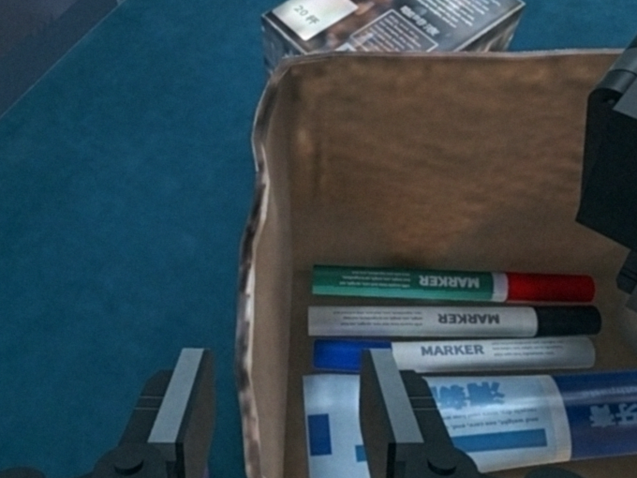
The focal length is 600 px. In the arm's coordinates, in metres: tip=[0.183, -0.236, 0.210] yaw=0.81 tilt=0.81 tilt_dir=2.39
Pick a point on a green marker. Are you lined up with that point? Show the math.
Green marker: pixel (489, 291)
Where the gripper would land, going straight down: (293, 469)
Gap right in the picture ≈ 0.100 m
Gap up in the picture ≈ 0.082 m
Picture right, in the arm's axes = (cos(yaw), sin(yaw)) = (cos(0.81), sin(0.81)) = (0.689, 0.724)
Picture up, in the arm's axes = (-sin(yaw), cos(yaw)) = (-0.724, 0.689)
Move = gap right * picture right + gap up * picture up = 0.100 * (0.689, 0.724) + 0.082 * (-0.724, 0.689) = (0.010, 0.129) m
New position = tip + move = (0.183, -0.236) + (0.010, 0.129) = (0.193, -0.107) m
Distance to move = sqrt(0.010^2 + 0.129^2) = 0.129 m
Lined up (within 0.02 m)? 0.129 >= 0.02, so no
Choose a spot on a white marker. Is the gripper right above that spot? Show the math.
White marker: pixel (364, 316)
Where the gripper would land, going straight down: (293, 469)
Gap right in the picture ≈ 0.036 m
Gap up in the picture ≈ 0.068 m
Picture right, in the arm's axes = (cos(yaw), sin(yaw)) = (cos(0.81), sin(0.81)) = (0.689, 0.724)
Picture up, in the arm's axes = (-sin(yaw), cos(yaw)) = (-0.724, 0.689)
Move = gap right * picture right + gap up * picture up = 0.036 * (0.689, 0.724) + 0.068 * (-0.724, 0.689) = (-0.024, 0.073) m
New position = tip + move = (0.183, -0.236) + (-0.024, 0.073) = (0.159, -0.163) m
Distance to move = sqrt((-0.024)^2 + 0.073^2) = 0.077 m
Lined up (within 0.02 m)? 0.077 >= 0.02, so no
